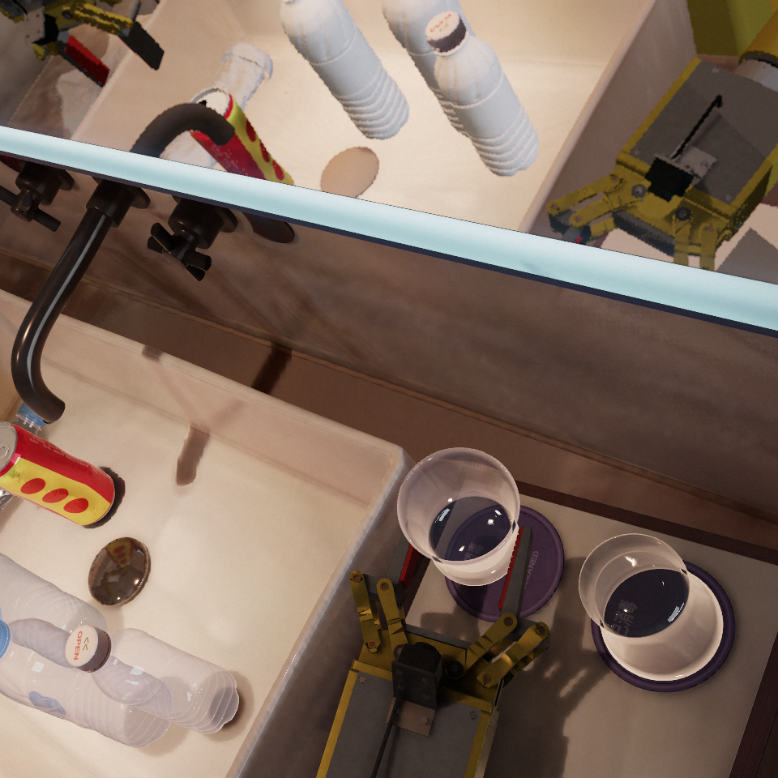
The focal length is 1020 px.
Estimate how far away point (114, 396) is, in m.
1.089
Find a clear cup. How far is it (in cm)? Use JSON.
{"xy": [481, 508], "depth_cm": 69.9}
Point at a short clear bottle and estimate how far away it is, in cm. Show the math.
Location: (164, 673)
Endpoints: (153, 713), (180, 649)
Apparent size = sqrt((180 - 153)^2 + (713 - 649)^2) = 69 px
Physical size ≈ 5.2 cm
Distance = focal length * physical size / apparent size = 1020 * 5.2 / 69 = 76.9 cm
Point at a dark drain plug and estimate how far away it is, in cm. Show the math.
Location: (117, 568)
Endpoints: (101, 604), (134, 538)
Apparent size = sqrt((134 - 101)^2 + (604 - 538)^2) = 74 px
Physical size ≈ 6.8 cm
Distance = focal length * physical size / apparent size = 1020 * 6.8 / 74 = 93.7 cm
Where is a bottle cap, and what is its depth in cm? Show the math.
Location: (83, 643)
Endpoints: (67, 640), (109, 656)
Apparent size = sqrt((109 - 67)^2 + (656 - 640)^2) = 45 px
Physical size ≈ 3.4 cm
Distance = focal length * physical size / apparent size = 1020 * 3.4 / 45 = 77.1 cm
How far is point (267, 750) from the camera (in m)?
0.715
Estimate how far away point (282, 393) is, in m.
1.041
